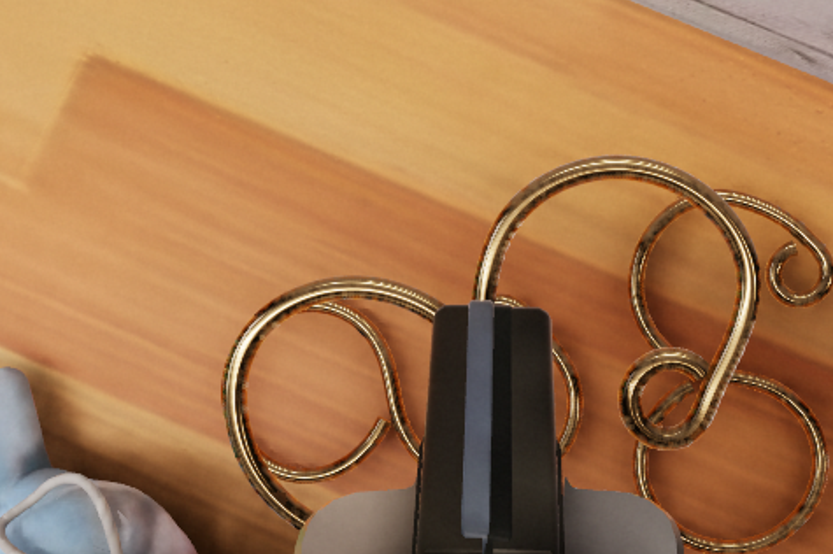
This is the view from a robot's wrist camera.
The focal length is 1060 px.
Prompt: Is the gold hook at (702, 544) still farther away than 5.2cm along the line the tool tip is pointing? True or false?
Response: false

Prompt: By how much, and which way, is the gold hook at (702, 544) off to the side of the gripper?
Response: right by 4.0cm

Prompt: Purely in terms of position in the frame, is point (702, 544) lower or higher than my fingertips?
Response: lower

